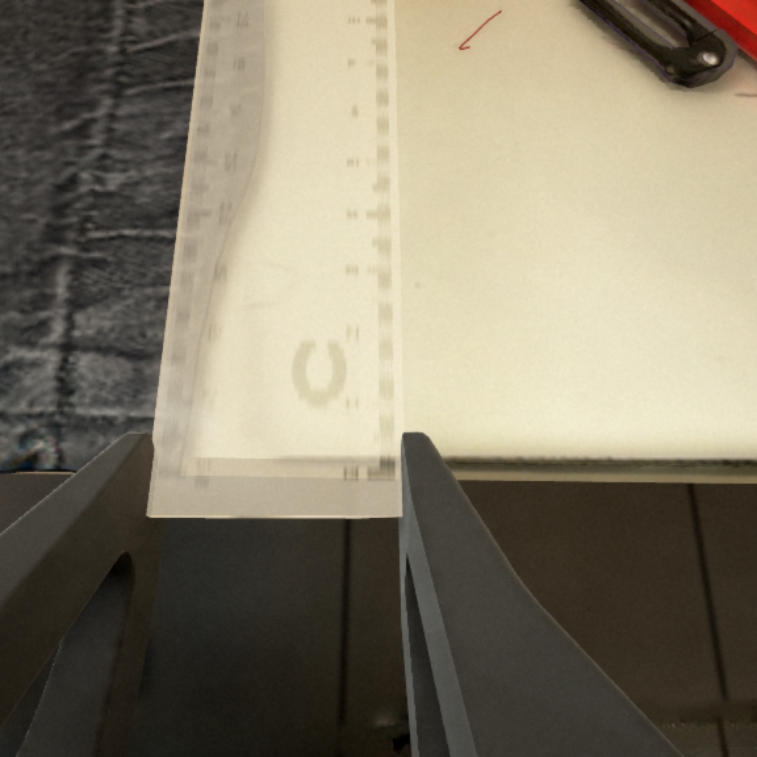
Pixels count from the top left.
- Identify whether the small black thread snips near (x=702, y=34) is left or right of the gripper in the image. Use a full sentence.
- To grasp the small black thread snips near (x=702, y=34), the jaws have to slide right.
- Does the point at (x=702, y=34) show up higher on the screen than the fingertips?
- Yes.
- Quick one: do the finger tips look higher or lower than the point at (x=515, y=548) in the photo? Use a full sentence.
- In the photo, the finger tips appear higher than the point at (x=515, y=548).
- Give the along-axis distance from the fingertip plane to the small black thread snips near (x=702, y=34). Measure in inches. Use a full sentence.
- The gripper's remaining advance to be level with the small black thread snips near (x=702, y=34) is 5.2 inches.
